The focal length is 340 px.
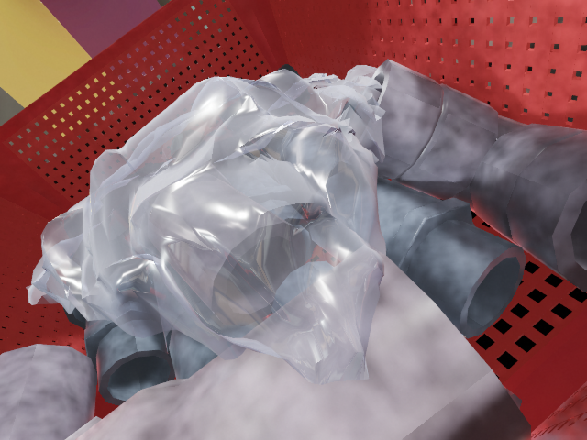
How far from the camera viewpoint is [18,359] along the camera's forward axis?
0.120 metres

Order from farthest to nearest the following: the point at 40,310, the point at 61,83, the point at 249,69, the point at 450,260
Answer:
1. the point at 249,69
2. the point at 61,83
3. the point at 40,310
4. the point at 450,260

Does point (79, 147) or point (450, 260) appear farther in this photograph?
point (79, 147)

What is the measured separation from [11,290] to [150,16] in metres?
0.212

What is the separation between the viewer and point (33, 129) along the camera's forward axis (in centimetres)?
25.9

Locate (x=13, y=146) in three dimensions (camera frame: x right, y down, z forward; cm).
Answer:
(-21.1, -5.6, 25.8)

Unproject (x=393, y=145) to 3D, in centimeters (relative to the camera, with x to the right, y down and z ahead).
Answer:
(3.4, -2.5, 11.6)

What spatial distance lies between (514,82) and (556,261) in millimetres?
75

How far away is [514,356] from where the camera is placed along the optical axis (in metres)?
0.105

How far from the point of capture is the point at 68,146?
27.0cm

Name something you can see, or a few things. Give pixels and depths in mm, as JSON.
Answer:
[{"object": "clear plastic bag", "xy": [190, 252], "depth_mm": 40}]

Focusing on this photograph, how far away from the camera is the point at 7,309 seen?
0.175m

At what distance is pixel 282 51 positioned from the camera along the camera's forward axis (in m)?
0.289

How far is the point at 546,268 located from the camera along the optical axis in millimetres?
117

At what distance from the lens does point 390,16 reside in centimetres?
16.2

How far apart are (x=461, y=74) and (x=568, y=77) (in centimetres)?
4.2

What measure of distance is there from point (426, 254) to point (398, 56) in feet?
0.379

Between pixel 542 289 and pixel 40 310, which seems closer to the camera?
pixel 542 289
